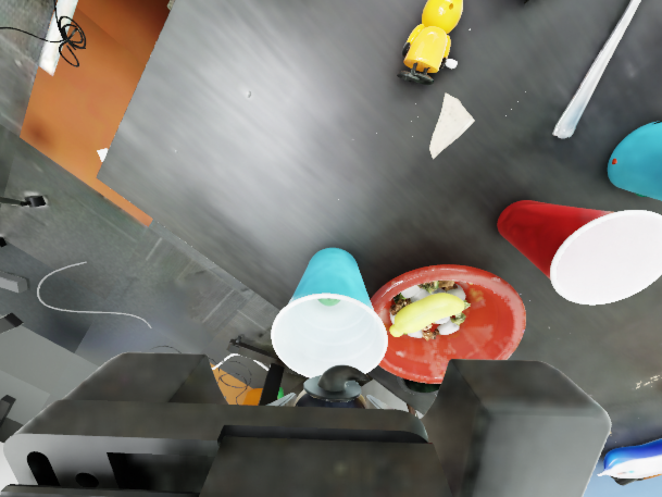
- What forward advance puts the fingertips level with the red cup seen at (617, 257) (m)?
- 0.084 meters
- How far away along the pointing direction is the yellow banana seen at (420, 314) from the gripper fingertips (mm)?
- 136 millimeters
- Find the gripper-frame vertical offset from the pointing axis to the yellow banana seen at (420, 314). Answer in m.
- down: 0.031 meters
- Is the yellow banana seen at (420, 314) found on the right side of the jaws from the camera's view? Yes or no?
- yes
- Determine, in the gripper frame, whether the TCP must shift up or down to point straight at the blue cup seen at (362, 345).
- down
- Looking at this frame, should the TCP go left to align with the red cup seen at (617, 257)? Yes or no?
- no
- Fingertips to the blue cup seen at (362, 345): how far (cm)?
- 9.4 centimeters
